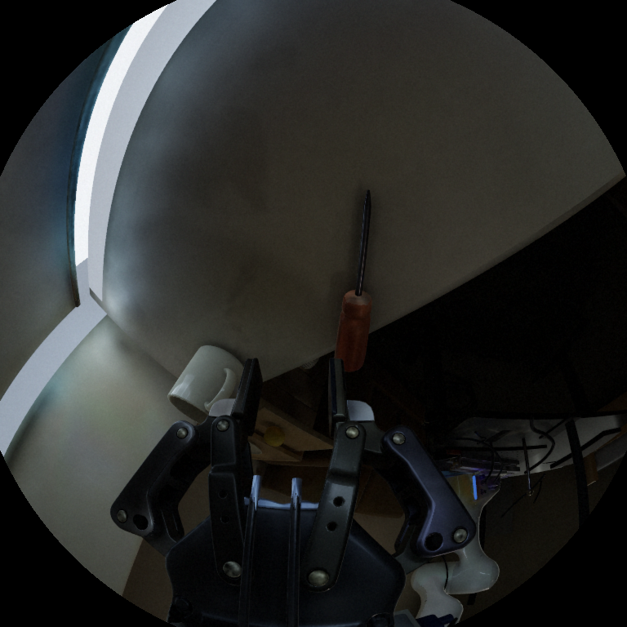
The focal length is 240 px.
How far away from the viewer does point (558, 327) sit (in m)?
0.885

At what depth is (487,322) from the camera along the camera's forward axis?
103.5cm

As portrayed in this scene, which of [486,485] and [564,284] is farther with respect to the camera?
[564,284]

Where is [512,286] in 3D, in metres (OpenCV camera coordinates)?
(0.982, -0.135, 0.868)

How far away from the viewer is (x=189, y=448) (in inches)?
3.03

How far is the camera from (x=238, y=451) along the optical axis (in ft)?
0.251

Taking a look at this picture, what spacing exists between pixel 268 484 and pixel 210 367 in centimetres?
123.6

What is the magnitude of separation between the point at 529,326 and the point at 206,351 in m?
1.551

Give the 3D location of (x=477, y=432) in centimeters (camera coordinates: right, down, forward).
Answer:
(38.6, 28.0, 41.2)

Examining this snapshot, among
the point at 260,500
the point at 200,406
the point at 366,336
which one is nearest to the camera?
the point at 260,500

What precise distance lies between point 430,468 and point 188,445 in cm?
9.5

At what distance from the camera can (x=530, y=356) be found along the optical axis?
1.077 metres

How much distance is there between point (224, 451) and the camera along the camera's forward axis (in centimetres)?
7.5

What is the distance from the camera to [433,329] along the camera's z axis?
0.955 m

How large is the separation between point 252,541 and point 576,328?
170.4 cm

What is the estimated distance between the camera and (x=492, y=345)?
1.118 metres

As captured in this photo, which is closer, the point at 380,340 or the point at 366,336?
the point at 366,336
